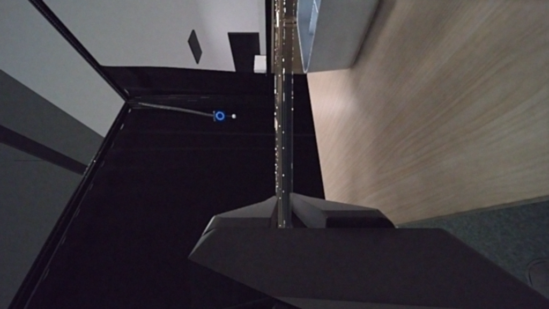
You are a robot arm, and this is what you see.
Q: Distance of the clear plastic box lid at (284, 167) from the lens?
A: About 10.7 centimetres.
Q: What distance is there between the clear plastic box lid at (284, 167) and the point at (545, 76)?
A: About 14.3 centimetres.
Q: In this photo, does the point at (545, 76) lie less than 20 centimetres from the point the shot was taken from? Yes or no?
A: Yes.
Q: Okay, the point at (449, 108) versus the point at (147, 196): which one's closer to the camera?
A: The point at (449, 108).
